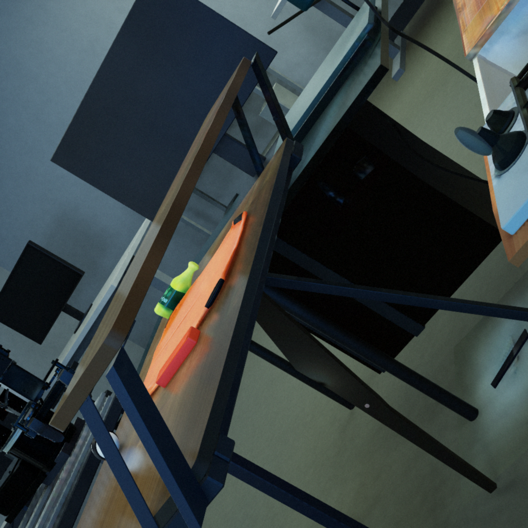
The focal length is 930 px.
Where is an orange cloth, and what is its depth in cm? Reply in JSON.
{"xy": [186, 315], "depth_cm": 138.8}
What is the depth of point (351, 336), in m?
1.96
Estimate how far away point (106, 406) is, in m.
1.57
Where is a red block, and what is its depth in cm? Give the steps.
Location: (171, 366)
Edges: (158, 385), (197, 329)
Size in the image = √((197 − 158)² + (385 − 329)²) = 68 px
Physical size ≈ 9.1 cm
Depth = focal length × physical size / size in the image = 930 × 9.1 / 68 = 124.5 cm
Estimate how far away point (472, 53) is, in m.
1.41
